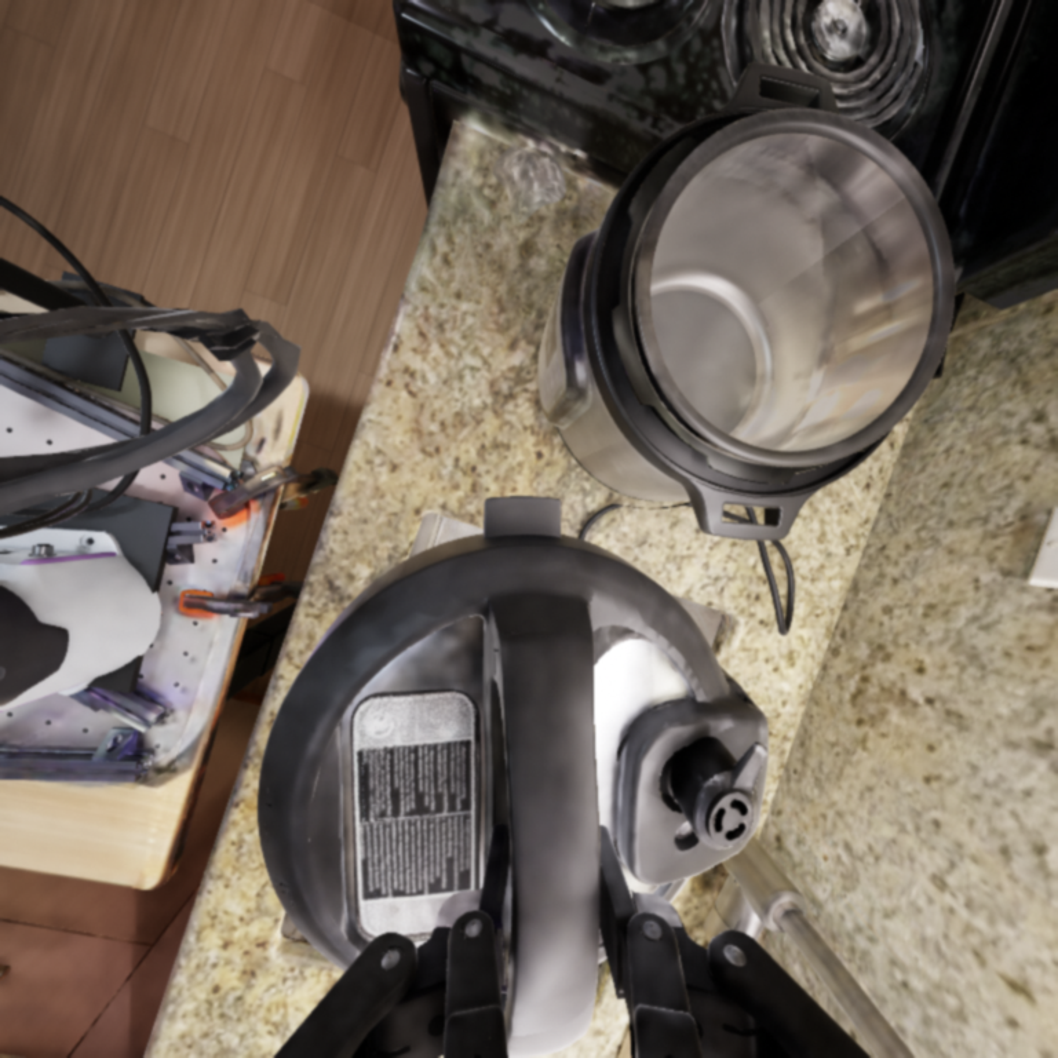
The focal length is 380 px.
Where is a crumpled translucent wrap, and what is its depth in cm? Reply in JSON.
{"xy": [531, 171], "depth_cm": 37.6}
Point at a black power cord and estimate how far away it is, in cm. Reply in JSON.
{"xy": [781, 623], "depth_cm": 40.4}
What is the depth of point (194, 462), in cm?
43.1
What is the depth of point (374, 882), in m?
0.155
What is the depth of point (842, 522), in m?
0.465
